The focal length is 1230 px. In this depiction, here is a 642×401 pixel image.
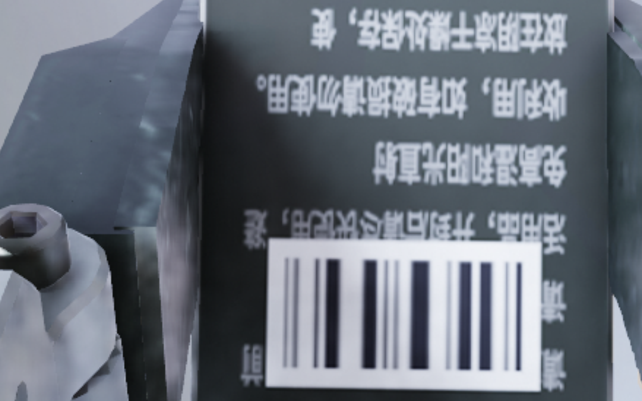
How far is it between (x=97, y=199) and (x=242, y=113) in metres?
0.029

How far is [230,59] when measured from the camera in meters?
0.109

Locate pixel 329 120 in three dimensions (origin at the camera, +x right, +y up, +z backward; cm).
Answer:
(0.1, 0.7, -10.8)

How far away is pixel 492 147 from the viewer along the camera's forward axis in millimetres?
108

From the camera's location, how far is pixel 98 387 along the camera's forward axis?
7.3 cm

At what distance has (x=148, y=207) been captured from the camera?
0.081 meters

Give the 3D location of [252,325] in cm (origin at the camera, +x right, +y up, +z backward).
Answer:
(-0.6, -1.1, -10.8)

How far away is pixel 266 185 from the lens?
0.108 meters

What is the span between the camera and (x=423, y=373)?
0.353 feet

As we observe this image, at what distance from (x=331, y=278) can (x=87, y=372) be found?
39 mm

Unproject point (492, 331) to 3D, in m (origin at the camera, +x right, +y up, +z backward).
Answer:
(0.015, -0.011, -0.108)

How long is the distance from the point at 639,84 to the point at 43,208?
1.99 inches

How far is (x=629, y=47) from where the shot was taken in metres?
0.105

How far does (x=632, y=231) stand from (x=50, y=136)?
4.7 cm

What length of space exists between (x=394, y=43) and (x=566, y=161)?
18mm

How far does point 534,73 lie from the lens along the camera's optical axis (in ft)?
0.357

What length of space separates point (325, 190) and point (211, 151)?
11 millimetres

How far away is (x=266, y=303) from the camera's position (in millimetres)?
108
